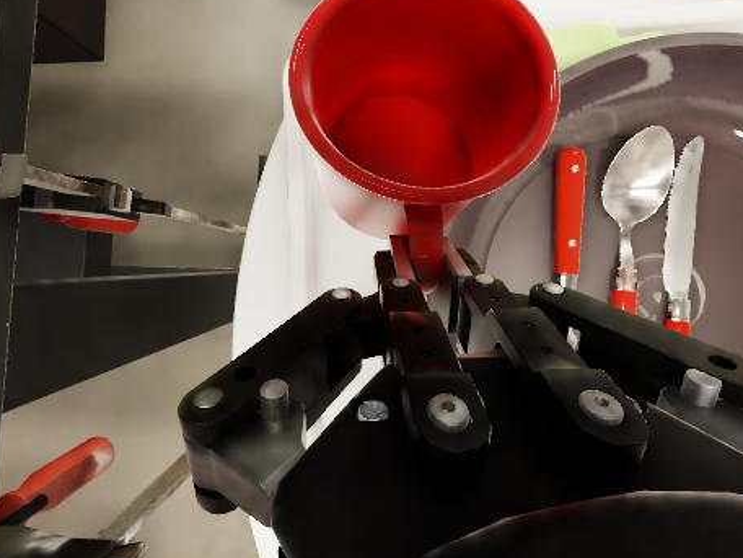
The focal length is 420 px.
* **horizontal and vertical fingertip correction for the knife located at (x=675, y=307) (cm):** right: 19 and down: 7
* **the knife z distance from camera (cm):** 27
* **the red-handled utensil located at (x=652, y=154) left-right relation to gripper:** right
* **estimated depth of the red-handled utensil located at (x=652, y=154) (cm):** 27
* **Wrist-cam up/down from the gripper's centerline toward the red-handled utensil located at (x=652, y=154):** up
